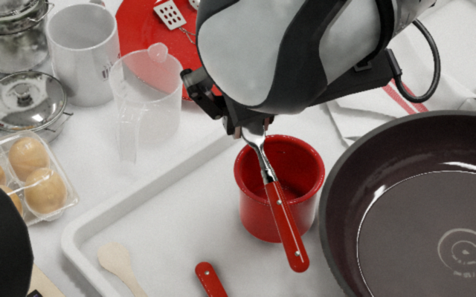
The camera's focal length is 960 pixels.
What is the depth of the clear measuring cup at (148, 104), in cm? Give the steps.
True size ≈ 10.7 cm
Edge pixels: (142, 49), (153, 144)
Apparent size = sqrt((153 - 142)^2 + (144 - 49)^2) = 96 px
Depth = focal length * true size / apparent size = 960 * 10.7 / 96 = 107.0 cm
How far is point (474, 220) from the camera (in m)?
1.024
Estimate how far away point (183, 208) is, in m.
1.039
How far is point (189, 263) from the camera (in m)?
0.993
